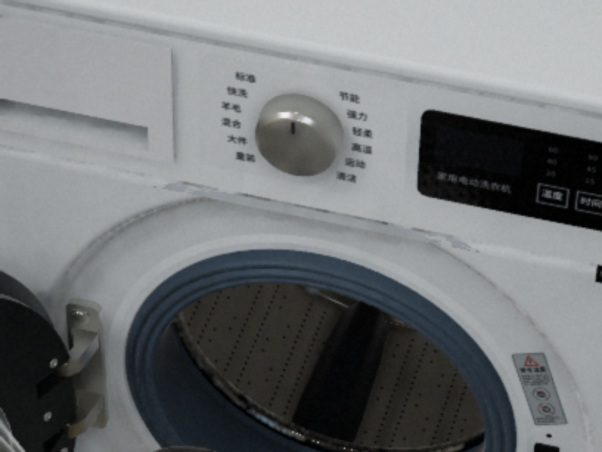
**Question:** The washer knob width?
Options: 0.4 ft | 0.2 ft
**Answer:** 0.2 ft

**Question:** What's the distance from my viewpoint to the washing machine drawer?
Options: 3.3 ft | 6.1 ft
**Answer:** 6.1 ft

